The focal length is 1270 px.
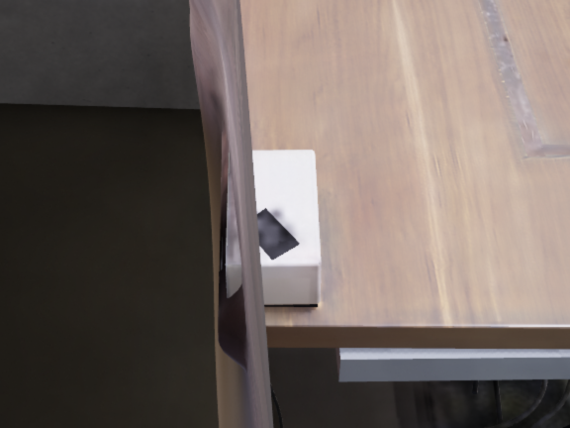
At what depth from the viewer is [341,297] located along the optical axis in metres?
0.973

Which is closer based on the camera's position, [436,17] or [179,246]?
[436,17]

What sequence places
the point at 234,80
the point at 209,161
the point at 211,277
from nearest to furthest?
1. the point at 234,80
2. the point at 209,161
3. the point at 211,277

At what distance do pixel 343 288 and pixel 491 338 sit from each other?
0.390 feet

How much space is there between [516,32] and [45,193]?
4.427ft

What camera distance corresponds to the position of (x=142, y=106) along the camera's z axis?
264.0cm

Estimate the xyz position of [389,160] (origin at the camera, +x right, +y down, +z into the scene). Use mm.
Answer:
(91, -46, 1106)

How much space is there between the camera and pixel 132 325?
7.096 ft

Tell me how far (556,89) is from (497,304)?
0.308 metres

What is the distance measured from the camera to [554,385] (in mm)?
2081

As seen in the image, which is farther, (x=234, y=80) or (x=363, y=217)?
(x=363, y=217)

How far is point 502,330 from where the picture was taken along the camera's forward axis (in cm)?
95.6

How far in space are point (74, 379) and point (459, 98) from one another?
108.5 cm

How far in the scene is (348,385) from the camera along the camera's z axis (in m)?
2.070

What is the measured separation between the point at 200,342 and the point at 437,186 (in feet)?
3.664

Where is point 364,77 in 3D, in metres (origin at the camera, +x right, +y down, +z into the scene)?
(0.076, -0.129, 1.203)

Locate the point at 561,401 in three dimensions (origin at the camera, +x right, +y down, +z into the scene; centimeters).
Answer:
(44.5, 30.2, 203.3)

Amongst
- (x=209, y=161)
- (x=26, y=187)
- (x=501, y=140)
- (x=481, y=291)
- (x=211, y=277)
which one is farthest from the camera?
(x=26, y=187)

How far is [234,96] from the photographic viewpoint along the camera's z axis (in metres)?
0.897

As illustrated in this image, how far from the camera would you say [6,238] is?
2324mm

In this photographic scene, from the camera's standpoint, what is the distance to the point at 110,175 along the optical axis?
2471 millimetres

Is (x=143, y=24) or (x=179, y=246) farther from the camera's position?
(x=143, y=24)

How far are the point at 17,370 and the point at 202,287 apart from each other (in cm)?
35.4
